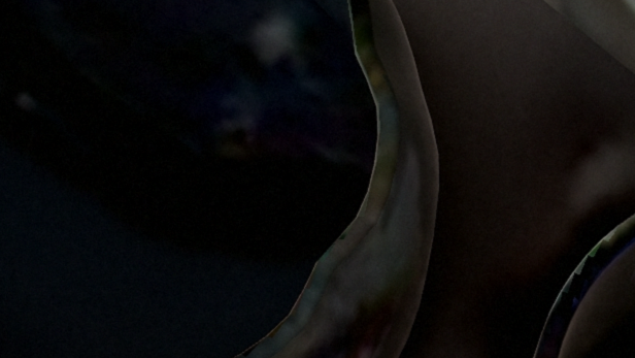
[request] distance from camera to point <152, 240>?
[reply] The camera is 48.9 centimetres from point <152, 240>.
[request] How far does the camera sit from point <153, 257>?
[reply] Somewhere near 48.8 centimetres.
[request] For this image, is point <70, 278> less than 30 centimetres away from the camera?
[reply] no
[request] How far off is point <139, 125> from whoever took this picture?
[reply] Estimated at 49.6 centimetres.
